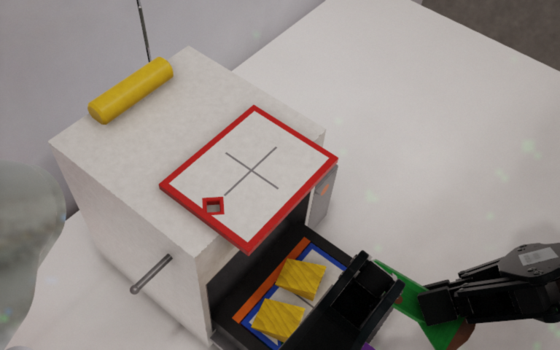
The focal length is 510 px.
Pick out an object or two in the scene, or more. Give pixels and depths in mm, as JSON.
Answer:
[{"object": "red-bordered white panel", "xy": [223, 173], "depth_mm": 355}, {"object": "wedge", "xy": [308, 278], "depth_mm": 442}]

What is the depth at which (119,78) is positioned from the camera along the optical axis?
521 mm

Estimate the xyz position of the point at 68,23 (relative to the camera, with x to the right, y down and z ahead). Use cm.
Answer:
(-17.9, -12.9, 43.6)

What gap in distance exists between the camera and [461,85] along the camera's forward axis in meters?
0.686

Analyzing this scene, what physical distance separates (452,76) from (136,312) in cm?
50.1

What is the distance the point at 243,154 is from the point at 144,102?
0.311ft

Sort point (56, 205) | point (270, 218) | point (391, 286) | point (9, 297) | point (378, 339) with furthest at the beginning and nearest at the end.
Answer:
1. point (378, 339)
2. point (270, 218)
3. point (391, 286)
4. point (56, 205)
5. point (9, 297)

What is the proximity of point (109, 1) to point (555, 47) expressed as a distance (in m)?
0.919

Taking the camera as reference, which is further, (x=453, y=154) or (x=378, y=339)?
(x=453, y=154)

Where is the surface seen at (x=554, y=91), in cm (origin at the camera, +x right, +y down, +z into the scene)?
(36.9, -11.2, 69.0)

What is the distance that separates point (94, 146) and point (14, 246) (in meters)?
0.266

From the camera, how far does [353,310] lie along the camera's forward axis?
0.227 m

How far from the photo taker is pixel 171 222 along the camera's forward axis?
13.22 inches

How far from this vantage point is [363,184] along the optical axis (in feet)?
1.897

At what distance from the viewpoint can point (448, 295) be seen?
29.6 cm

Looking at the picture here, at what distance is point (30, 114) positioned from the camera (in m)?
0.455

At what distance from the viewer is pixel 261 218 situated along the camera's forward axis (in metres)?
0.335

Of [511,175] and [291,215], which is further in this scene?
[511,175]
